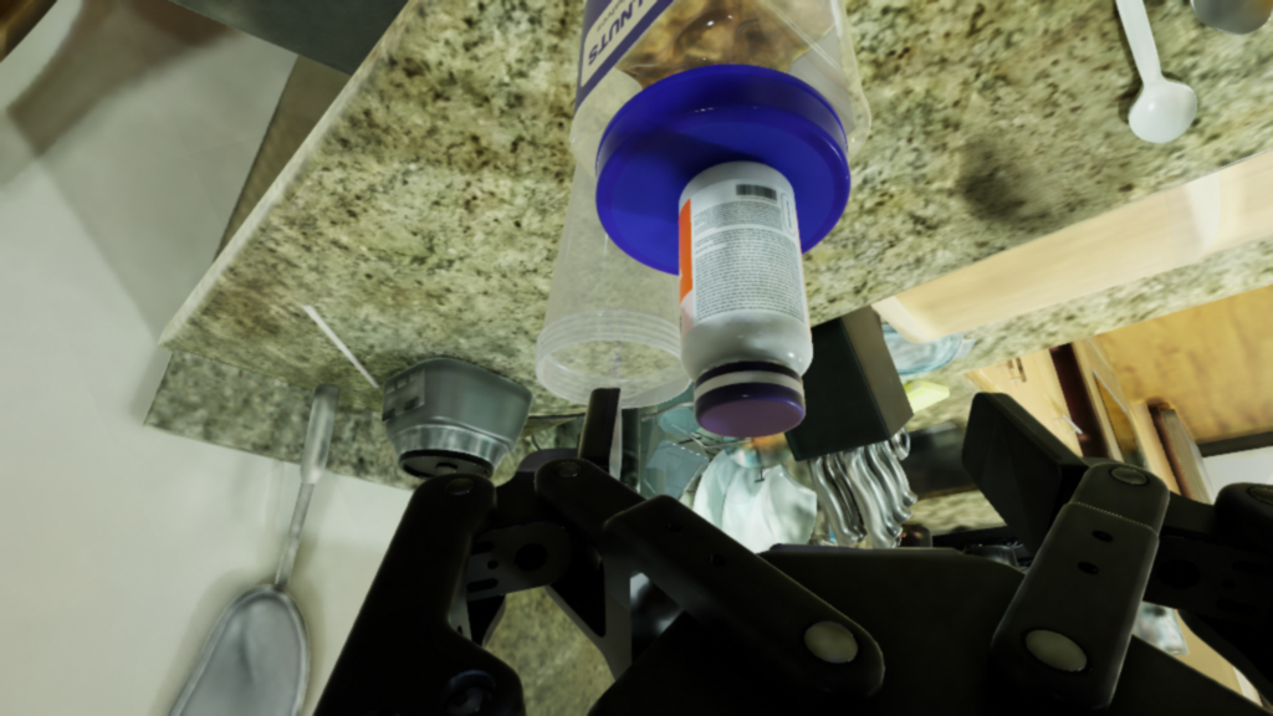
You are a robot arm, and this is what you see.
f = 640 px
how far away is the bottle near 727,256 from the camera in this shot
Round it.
~24 cm.

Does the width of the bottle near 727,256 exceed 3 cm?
Yes.

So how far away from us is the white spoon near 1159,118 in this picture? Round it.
~45 cm.

